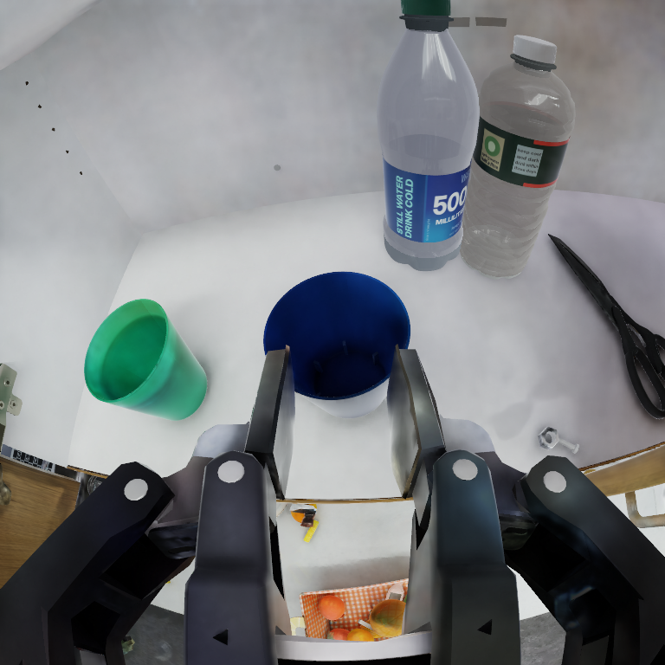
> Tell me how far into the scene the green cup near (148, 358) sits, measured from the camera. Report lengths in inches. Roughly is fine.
10 inches
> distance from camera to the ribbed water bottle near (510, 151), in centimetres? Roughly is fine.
17 centimetres
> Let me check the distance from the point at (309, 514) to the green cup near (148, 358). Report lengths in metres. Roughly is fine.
0.51 metres
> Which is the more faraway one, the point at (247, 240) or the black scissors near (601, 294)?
The point at (247, 240)
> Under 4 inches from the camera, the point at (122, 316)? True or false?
False
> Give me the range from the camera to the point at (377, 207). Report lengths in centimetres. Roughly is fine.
34 centimetres
